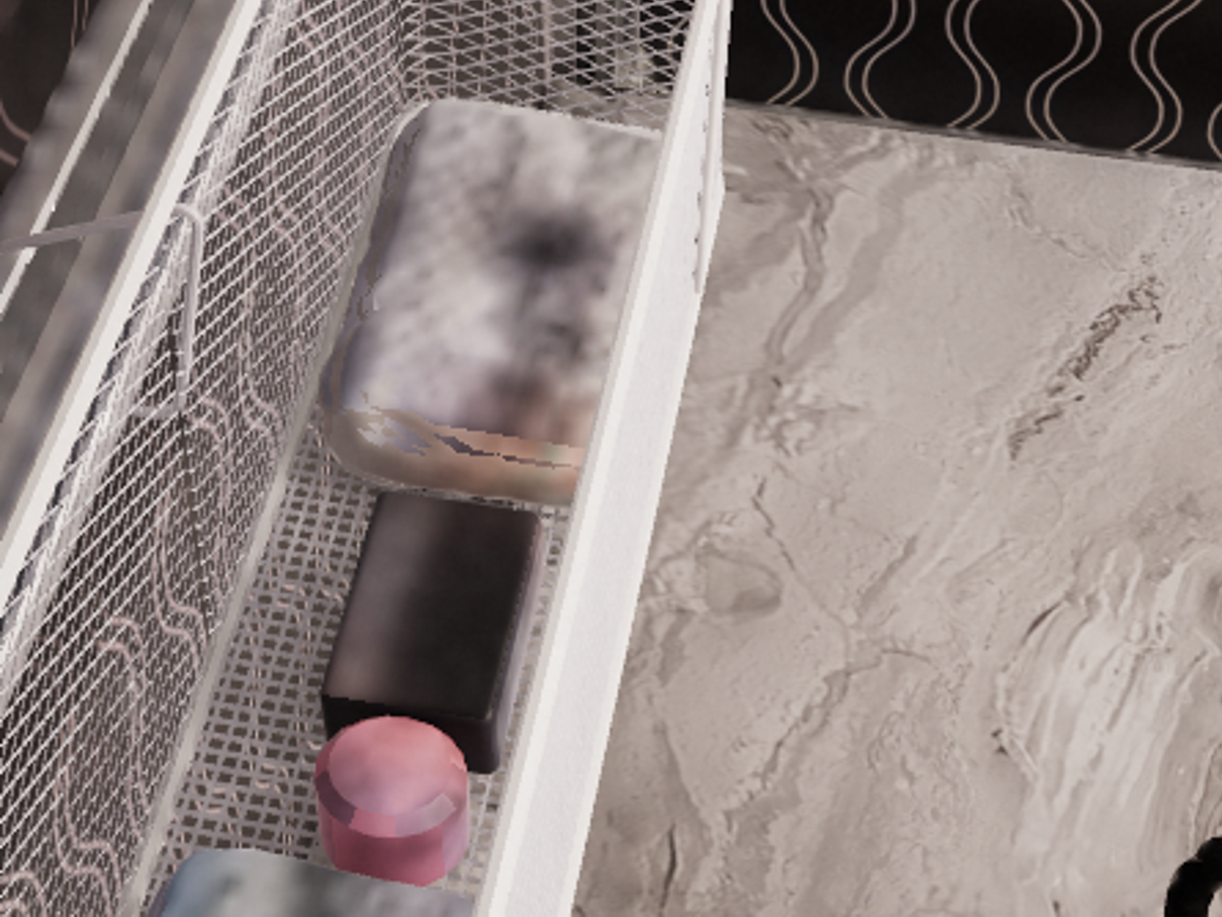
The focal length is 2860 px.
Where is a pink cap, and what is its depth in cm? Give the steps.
Pixel: (402, 772)
Endpoints: (316, 801), (469, 801)
Size in pixels = 469 - 316 = 153 px
Real size ~ 2.9 cm
Depth = focal length * real size / size in pixels = 2860 * 2.9 / 153 = 54.2 cm
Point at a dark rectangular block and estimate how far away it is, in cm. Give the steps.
Pixel: (459, 564)
Endpoints: (343, 606), (527, 648)
Size in pixels = sqrt((527 - 343)**2 + (648 - 606)**2) = 189 px
Real size ~ 3.8 cm
Depth = focal length * real size / size in pixels = 2860 * 3.8 / 189 = 57.5 cm
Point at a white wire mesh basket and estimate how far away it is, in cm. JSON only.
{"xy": [569, 745], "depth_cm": 53.1}
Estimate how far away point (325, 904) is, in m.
0.520
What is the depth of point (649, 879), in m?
0.936
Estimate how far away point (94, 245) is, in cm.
54.4
